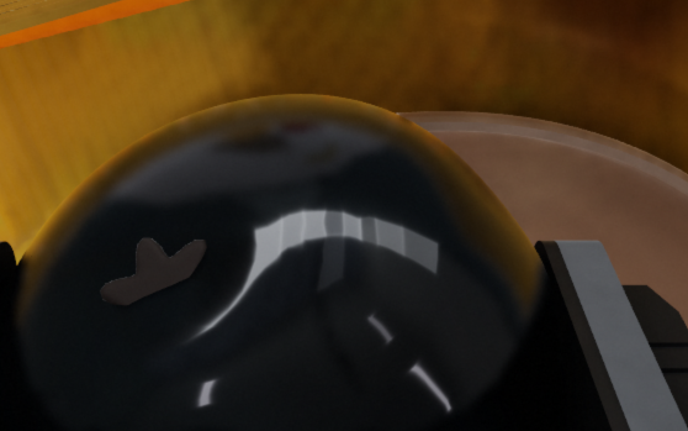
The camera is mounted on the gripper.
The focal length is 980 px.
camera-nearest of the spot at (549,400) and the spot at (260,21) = spot at (549,400)
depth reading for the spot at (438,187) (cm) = 10
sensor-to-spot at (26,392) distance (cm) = 9
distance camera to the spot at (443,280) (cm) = 9
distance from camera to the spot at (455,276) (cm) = 9
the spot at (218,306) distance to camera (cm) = 9
